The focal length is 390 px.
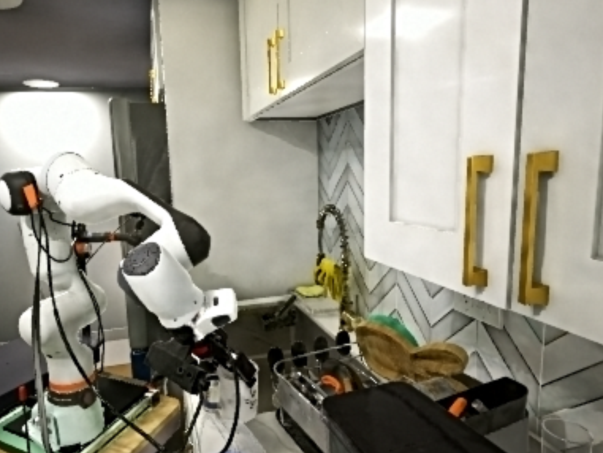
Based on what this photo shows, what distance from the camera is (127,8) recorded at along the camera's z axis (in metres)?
1.663

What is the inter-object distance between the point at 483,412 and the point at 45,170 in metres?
0.899

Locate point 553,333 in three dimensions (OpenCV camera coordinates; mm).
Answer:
(446, 195, 795)

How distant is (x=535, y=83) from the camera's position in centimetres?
42.6

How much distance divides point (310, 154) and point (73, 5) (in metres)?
1.227

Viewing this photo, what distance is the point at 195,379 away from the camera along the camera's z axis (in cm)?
58.8

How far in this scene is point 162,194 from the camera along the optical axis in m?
1.508

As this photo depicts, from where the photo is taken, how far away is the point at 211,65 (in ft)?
4.805

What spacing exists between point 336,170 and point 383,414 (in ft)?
3.788

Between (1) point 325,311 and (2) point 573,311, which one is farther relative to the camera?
(1) point 325,311

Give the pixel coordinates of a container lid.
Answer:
(401, 425)

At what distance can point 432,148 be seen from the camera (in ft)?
1.863

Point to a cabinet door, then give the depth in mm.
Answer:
(453,73), 525 mm

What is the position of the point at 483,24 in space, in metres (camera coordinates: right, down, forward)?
(0.195, -0.224, 0.471)

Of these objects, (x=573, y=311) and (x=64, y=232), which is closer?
(x=573, y=311)

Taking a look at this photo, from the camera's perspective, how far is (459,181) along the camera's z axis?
1.704 feet

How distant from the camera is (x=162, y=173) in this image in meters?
1.498

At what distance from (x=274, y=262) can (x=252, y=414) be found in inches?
36.22
